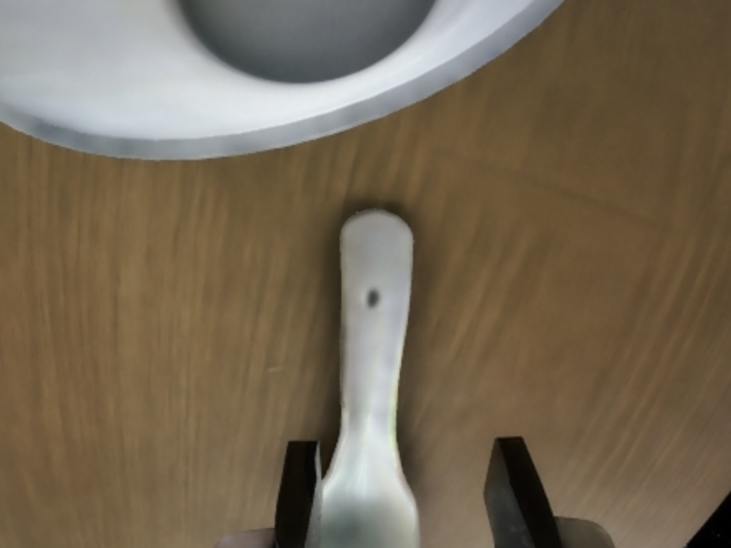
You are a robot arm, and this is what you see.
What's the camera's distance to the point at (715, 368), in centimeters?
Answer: Looking through the camera, the point at (715, 368) is about 15 cm away.
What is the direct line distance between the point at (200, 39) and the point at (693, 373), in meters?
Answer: The point at (693, 373) lies at a distance from the point at (200, 39) of about 0.19 m.
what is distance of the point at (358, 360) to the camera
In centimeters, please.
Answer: Measured from the camera, the point at (358, 360) is 13 cm away.
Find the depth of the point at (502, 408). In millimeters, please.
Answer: The point at (502, 408) lies at roughly 150 mm from the camera.
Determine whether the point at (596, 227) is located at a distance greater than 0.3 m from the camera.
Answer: no
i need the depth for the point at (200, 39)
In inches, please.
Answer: From where the picture was taken, the point at (200, 39) is about 4 in away.
